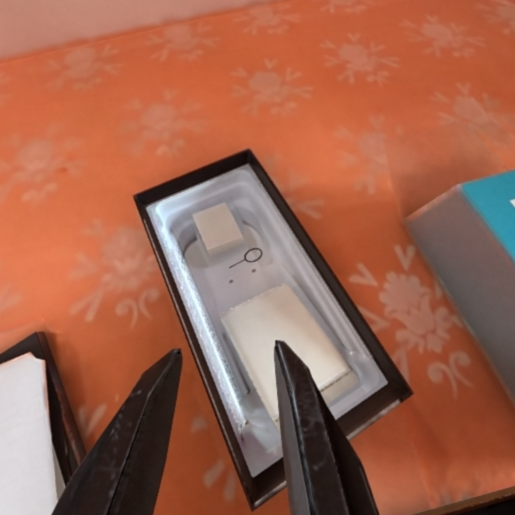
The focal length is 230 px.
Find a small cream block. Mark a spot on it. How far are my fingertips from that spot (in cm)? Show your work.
Where the fingertips would meet: at (227, 349), depth ≈ 9.5 cm
Small cream block: at (229, 236), depth ≈ 16.9 cm
Forward = object depth − fingertip depth = 16.9 − 9.5 = 7.4 cm
Right of the fingertips ≈ -0.4 cm
Down from the fingertips ≈ -4.3 cm
Straight-line distance = √(forward² + right² + down²) = √(7.4² + (-0.4)² + (-4.3)²) = 8.6 cm
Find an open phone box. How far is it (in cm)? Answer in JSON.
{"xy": [251, 485], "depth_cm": 11.3}
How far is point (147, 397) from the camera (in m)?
0.064
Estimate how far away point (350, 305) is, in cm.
13.7
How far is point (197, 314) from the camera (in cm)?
15.4
